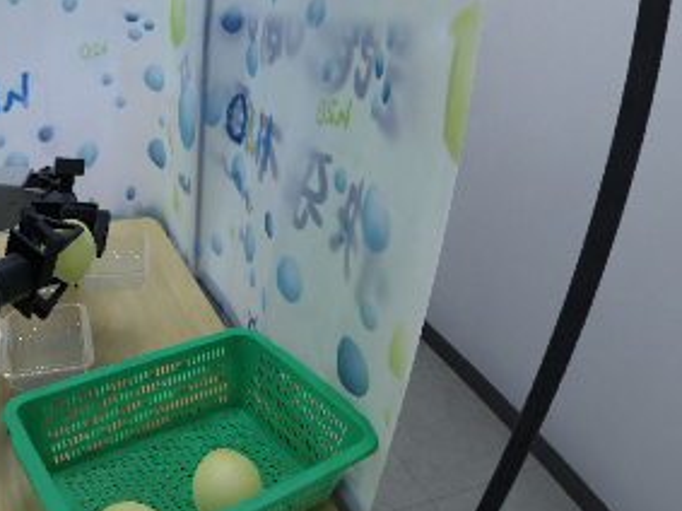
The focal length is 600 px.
Estimate depth: the surface at 654,227. Answer in meters. -> 1.53m.
Quick one: depth of the surface at 504,288? Answer in meters. -> 2.08m.
Tell me the distance from the viewpoint to the surface at 610,480. Answer in meters. -> 1.65m.
Which has more distance from the camera: the surface at 651,206 or the surface at 548,239? -> The surface at 548,239.
How much distance separates the camera from the surface at 459,478? Answer in meters. -> 1.78m.
Please compute the straight-line distance between the surface at 504,288 and the surface at 603,312. Answer in meters. -> 0.44m.
